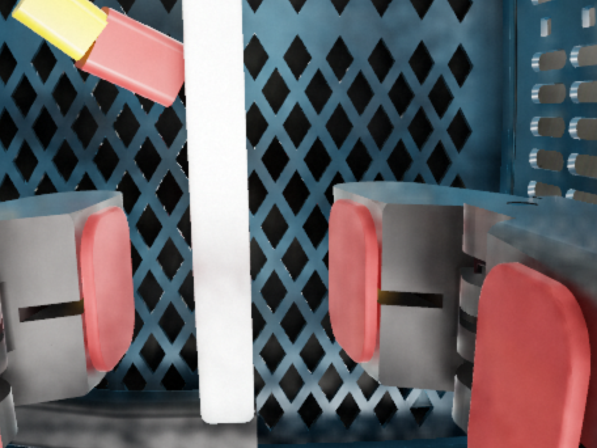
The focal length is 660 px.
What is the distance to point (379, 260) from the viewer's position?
131 millimetres

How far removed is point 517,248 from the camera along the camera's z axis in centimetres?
8.1

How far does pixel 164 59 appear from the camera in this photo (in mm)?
153

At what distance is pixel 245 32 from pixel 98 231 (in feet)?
0.277

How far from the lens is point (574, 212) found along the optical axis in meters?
0.102

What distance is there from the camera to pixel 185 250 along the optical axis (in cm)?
19.4

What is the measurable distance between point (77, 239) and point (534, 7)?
0.448ft

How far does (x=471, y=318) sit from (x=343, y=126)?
94 millimetres

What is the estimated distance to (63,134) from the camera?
0.185 m

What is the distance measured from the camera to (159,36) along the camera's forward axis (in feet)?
0.495

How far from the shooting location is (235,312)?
0.526 ft

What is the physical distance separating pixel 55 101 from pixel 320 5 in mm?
83

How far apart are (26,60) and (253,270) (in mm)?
94

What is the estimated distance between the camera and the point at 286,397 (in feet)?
0.670

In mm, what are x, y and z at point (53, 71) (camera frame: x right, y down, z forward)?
(-72, -46, 182)

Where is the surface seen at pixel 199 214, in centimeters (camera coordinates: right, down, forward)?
(-2.4, -0.2, 15.6)

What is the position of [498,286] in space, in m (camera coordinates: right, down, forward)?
(0.026, 0.008, 0.082)
